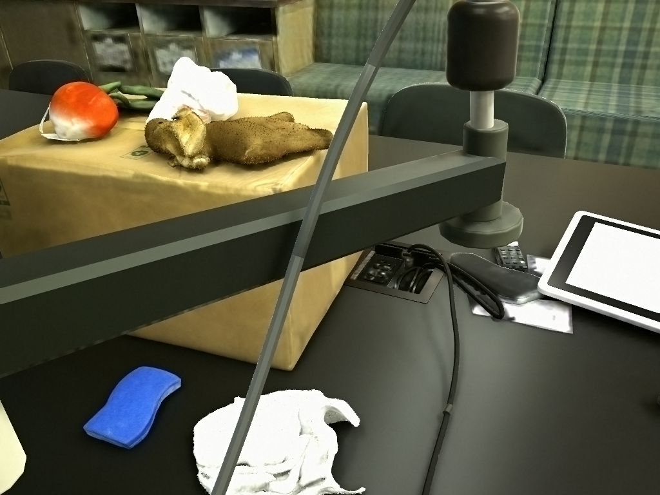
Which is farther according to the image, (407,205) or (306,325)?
(306,325)

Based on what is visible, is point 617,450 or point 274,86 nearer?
point 617,450

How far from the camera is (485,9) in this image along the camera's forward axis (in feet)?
0.656

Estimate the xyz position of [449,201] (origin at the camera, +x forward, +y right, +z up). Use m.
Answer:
(0.216, 0.045, 0.017)

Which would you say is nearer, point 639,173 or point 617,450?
point 617,450

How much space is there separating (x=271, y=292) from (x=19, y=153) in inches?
15.14

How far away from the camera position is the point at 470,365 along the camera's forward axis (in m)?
0.774

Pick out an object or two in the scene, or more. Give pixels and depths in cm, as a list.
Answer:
- blue sponge [143,396]: 71.1 cm
- brown moose [281,131]: 69.6 cm
- note sheet [553,315]: 85.6 cm
- tablet [599,250]: 89.8 cm

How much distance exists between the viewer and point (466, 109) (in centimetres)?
156.7

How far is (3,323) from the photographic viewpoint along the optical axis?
121 mm

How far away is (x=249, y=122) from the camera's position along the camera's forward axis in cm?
72.2

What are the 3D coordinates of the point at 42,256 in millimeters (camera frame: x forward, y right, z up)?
(135, -67, -2)

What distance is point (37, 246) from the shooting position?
0.826 meters

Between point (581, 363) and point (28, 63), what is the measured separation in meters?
2.312

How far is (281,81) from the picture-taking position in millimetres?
1883

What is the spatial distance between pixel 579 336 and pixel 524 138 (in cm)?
82.0

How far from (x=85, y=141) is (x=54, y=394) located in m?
0.347

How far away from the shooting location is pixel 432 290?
923 mm
